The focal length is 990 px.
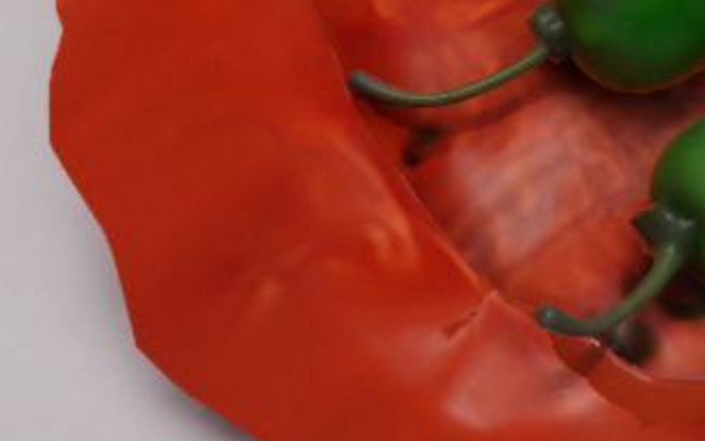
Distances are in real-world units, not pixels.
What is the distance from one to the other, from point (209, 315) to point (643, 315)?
0.08 metres

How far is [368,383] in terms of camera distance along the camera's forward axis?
17.7 centimetres

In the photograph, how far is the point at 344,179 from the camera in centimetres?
17.9

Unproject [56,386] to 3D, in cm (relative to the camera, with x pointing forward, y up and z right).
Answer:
(21.4, -3.5, -6.3)

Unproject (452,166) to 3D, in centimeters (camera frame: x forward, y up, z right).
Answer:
(20.4, 1.1, 2.1)

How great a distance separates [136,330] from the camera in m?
0.19

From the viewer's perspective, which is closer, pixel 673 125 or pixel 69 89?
pixel 69 89

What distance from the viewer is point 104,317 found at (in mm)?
218

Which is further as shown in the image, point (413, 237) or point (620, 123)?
point (620, 123)

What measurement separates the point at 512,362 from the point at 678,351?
36mm

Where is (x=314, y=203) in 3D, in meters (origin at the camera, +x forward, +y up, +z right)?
(0.180, 0.003, -0.007)

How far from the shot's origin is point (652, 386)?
167mm

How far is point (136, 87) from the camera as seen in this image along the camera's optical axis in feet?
0.58

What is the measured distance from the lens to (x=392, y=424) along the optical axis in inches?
6.92

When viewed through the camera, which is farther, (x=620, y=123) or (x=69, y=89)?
(x=620, y=123)

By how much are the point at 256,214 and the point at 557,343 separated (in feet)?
0.20

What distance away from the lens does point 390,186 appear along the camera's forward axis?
0.588 ft

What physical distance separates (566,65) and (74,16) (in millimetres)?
99

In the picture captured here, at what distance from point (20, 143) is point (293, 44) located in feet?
0.29

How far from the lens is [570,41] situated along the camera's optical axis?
0.19 m

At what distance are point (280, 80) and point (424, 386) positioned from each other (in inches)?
2.37
